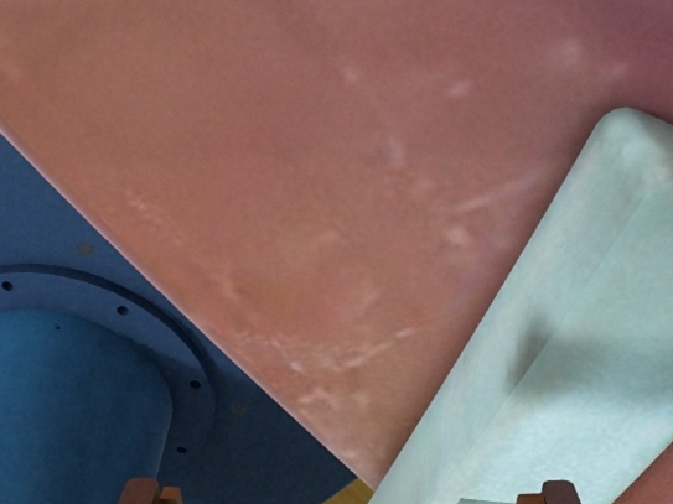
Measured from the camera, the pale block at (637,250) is twelve centimetres away.
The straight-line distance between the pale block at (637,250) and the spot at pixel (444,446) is seven centimetres.
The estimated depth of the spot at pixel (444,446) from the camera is sixteen centimetres.
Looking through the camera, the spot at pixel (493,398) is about fourteen centimetres away.
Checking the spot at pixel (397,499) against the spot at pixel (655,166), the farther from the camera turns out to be the spot at pixel (397,499).
